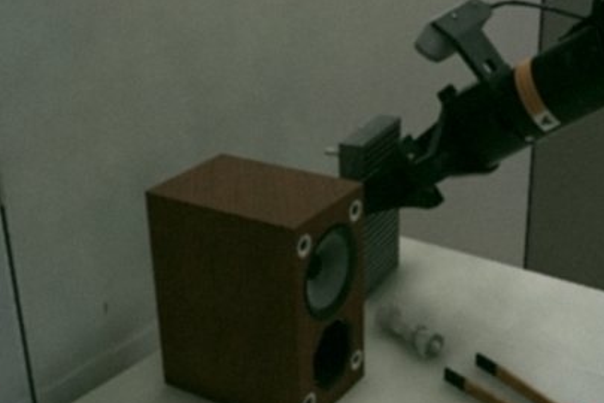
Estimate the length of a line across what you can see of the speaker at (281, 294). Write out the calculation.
Actual size ~ 14.5 cm
Edges: (155, 294), (363, 294)
Size in pixels = 363 - 155 = 208 px
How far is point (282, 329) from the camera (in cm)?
61.0
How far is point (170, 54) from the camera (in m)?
0.72
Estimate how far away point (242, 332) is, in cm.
63.2
